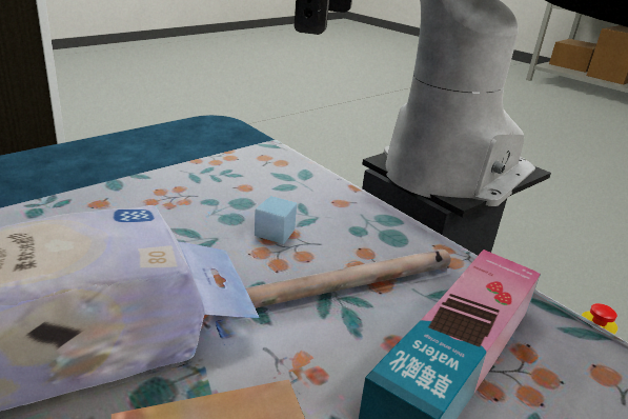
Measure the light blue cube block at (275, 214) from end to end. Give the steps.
Physical size ≈ 4.9 cm
Edges: (269, 239), (280, 197)
Size in the image = √((280 - 269)² + (239 - 197)²) = 43 px
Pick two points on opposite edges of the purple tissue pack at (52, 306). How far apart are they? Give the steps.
Physical size ≈ 13.4 cm
Edges: (36, 220), (68, 392)
Size in the image = √((68 - 36)² + (392 - 220)²) = 175 px
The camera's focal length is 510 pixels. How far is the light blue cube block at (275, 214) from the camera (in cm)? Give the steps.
Depth = focal length · physical size / size in the image = 510 · 4.9 / 43 = 58.1 cm
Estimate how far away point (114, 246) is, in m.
0.39
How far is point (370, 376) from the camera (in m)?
0.35
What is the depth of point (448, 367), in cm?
35.7
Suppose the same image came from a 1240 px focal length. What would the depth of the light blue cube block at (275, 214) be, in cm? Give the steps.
Depth = focal length · physical size / size in the image = 1240 · 4.9 / 43 = 141.3 cm
